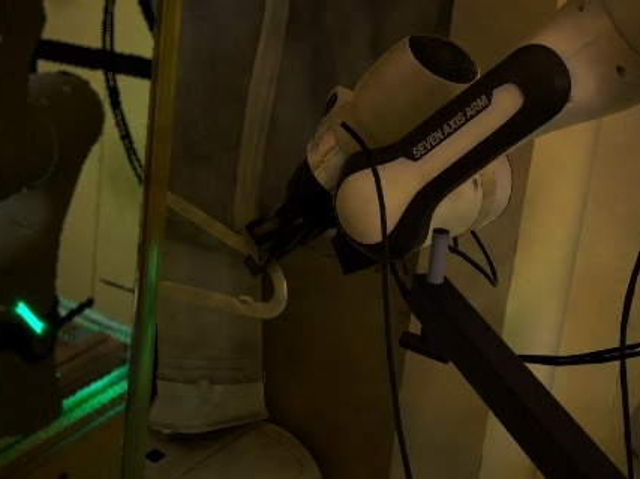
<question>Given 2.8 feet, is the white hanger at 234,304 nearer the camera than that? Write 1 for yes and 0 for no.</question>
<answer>0</answer>
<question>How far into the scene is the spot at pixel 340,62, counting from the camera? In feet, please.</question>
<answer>Judging by eye, the spot at pixel 340,62 is 5.4 feet from the camera.</answer>
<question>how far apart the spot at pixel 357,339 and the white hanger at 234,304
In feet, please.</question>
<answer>A straight line from the spot at pixel 357,339 to the white hanger at 234,304 would be 1.6 feet long.</answer>
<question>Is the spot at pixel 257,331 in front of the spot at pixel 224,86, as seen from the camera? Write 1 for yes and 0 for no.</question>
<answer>0</answer>
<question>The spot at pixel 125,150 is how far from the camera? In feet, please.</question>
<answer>From where the picture was taken, the spot at pixel 125,150 is about 3.3 feet away.</answer>
